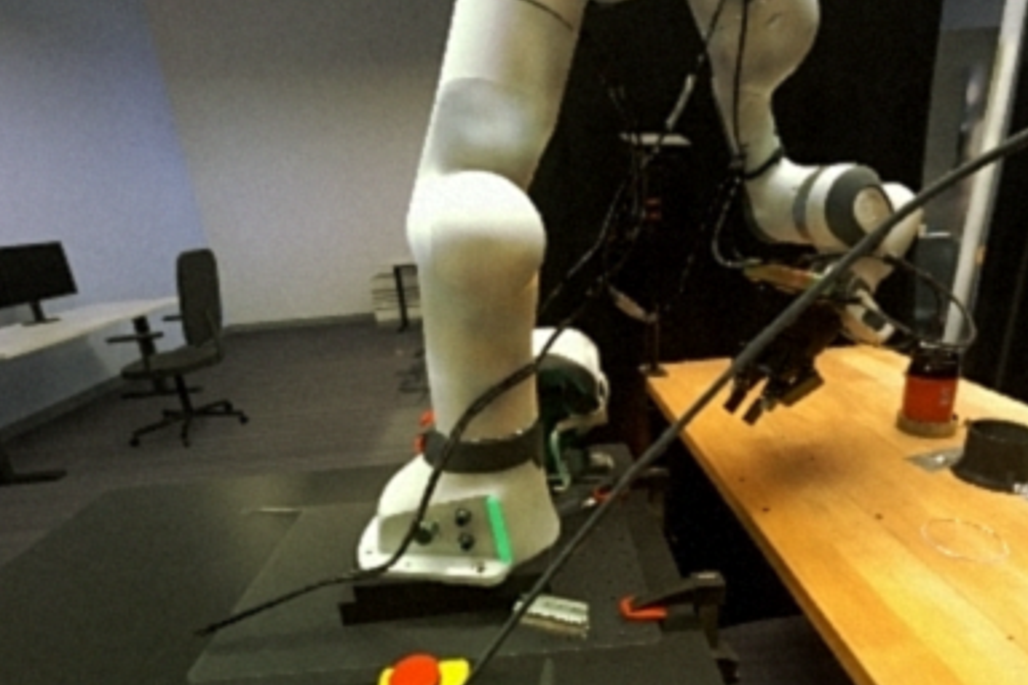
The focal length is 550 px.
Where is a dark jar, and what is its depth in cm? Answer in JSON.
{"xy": [940, 375], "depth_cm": 83.4}
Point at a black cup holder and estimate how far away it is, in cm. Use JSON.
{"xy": [981, 464], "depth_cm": 72.8}
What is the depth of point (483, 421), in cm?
53.5
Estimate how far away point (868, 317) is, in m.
0.691
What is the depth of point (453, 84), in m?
0.466
